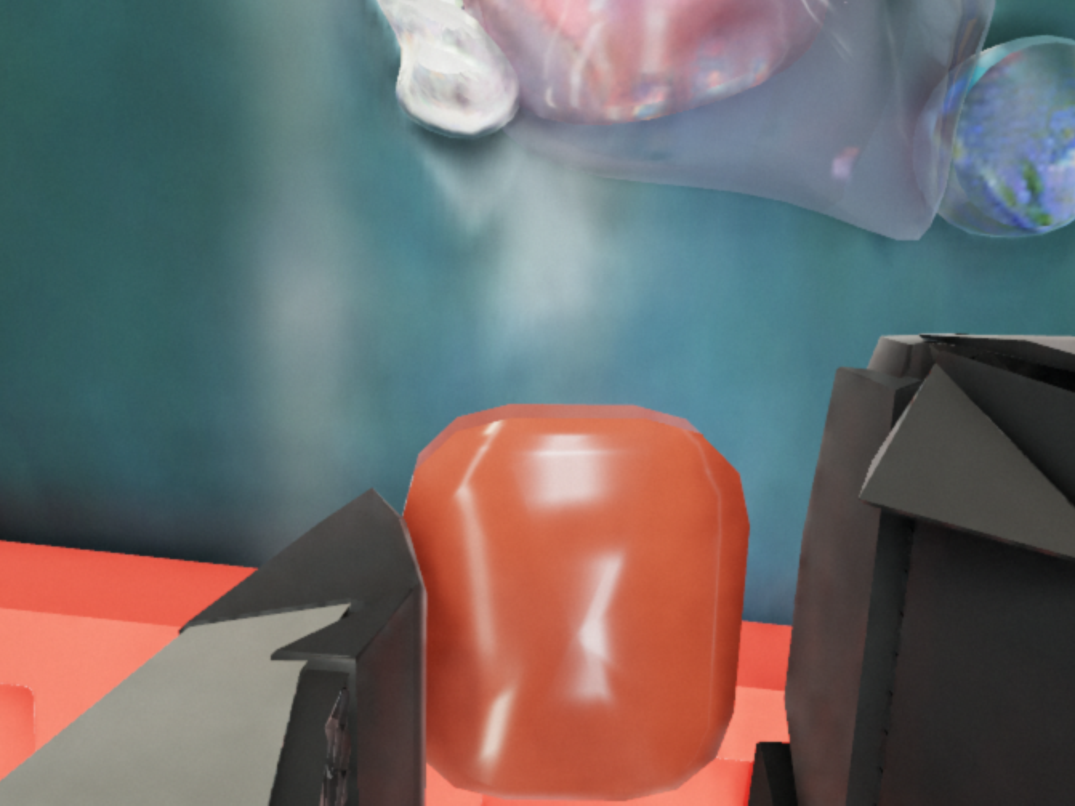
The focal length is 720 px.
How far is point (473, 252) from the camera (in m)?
0.131
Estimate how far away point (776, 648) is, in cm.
13.3
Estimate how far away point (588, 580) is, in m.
0.065
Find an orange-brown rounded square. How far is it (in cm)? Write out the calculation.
Pixel: (571, 539)
Edges: (575, 405), (575, 801)
Size in pixels = 801 − 405 = 396 px
Real size ≈ 3.9 cm
Depth = focal length × real size / size in pixels = 720 × 3.9 / 396 = 7.1 cm
